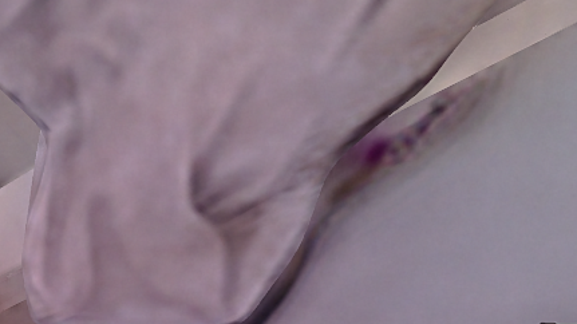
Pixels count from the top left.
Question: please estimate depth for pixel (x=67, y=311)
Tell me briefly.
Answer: Somewhere near 22.5 centimeters.

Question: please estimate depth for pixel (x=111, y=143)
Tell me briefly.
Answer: Somewhere near 20.3 centimeters.

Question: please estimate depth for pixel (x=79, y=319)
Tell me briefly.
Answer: Somewhere near 22.7 centimeters.

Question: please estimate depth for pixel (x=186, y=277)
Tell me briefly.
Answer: Somewhere near 21.9 centimeters.

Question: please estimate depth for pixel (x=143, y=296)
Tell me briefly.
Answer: Somewhere near 22.1 centimeters.

